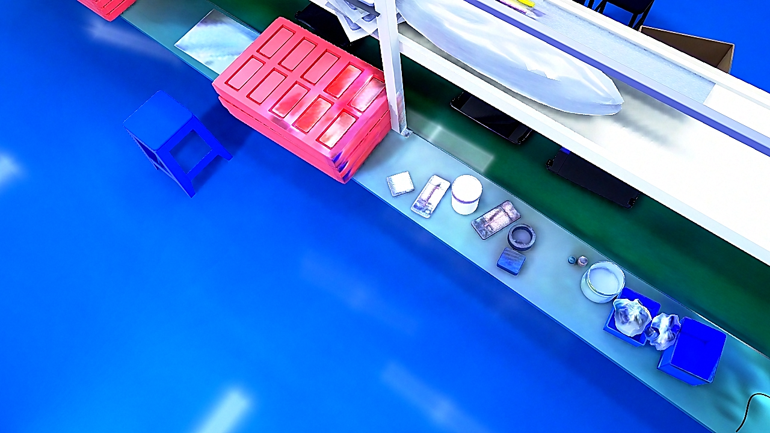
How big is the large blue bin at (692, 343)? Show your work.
Actual span ≈ 23.6 cm
Edge pixels: (643, 331), (718, 363)
Span in the image = sqrt((718 - 643)^2 + (363 - 331)^2) = 82 px
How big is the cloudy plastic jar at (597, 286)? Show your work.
Actual span ≈ 14.8 cm
Edge pixels: (587, 297), (618, 266)
Span in the image = sqrt((618 - 587)^2 + (297 - 266)^2) = 44 px
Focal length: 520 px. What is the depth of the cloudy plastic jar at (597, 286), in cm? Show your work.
Distance from the camera = focal length * actual span / span in the image = 520 * 14.8 / 44 = 174.9 cm
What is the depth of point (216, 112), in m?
3.259
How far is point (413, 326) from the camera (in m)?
2.611
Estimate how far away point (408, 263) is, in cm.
274.8
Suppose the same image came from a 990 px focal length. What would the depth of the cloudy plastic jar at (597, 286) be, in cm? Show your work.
Distance from the camera = focal length * actual span / span in the image = 990 * 14.8 / 44 = 333.0 cm
